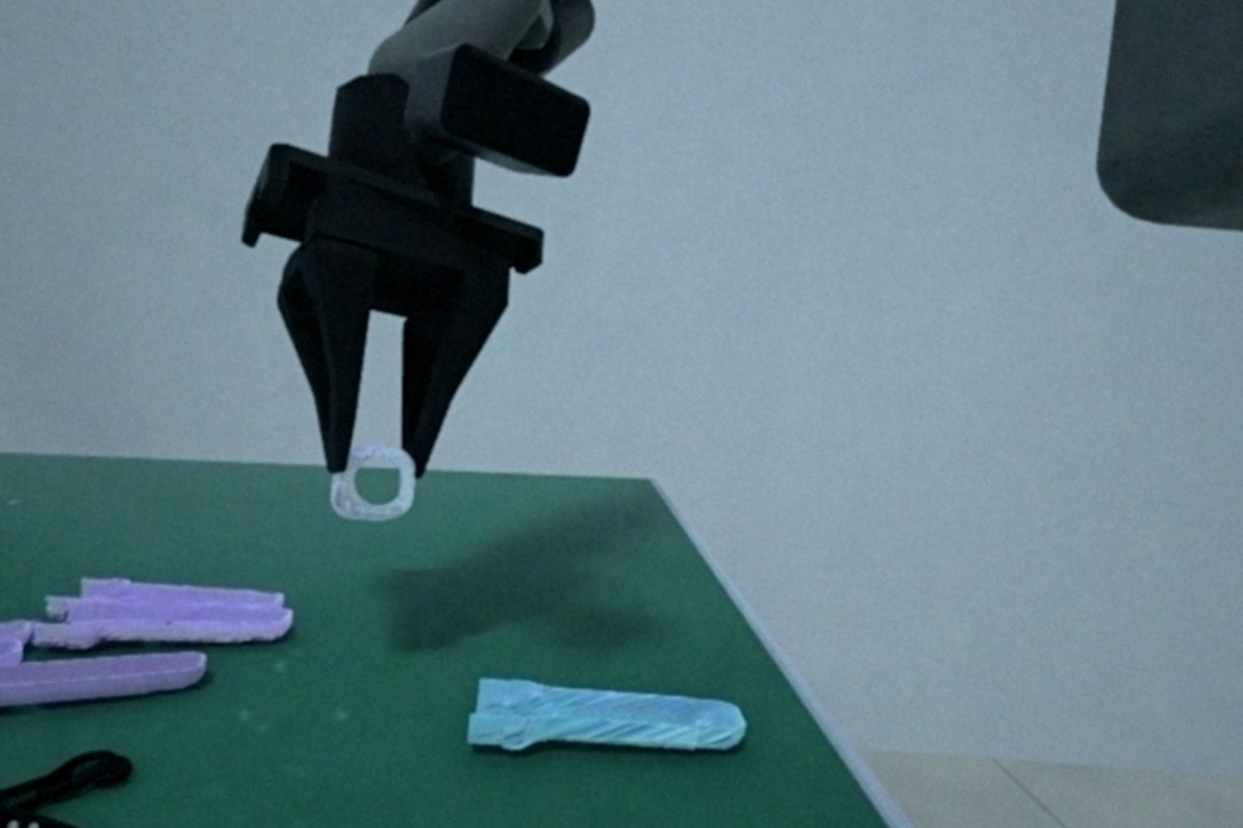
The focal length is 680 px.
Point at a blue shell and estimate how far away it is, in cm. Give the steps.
Position in the image: (641, 719)
Edges: (476, 710), (740, 737)
Span in pixels = sqrt((740 - 476)^2 + (737 - 710)^2) = 265 px
Physical span ≈ 8.9 cm
Distance from the camera = focal length * physical span / span in pixels = 680 * 8.9 / 265 = 22.8 cm
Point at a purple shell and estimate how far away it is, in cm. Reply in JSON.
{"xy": [115, 678], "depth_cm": 23.0}
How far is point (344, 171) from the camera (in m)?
0.228
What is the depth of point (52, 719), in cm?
22.0
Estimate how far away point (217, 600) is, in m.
0.312
